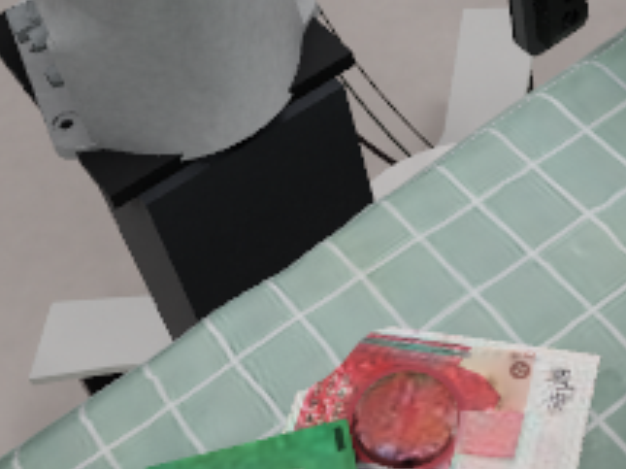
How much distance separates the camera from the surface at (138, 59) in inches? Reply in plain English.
The surface at (138, 59) sits about 29.9 in away.

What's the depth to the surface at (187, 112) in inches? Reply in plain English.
30.8 in or so.

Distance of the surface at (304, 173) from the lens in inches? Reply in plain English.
Its depth is about 33.6 in.

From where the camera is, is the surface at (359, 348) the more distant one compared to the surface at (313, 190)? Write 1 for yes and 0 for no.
0

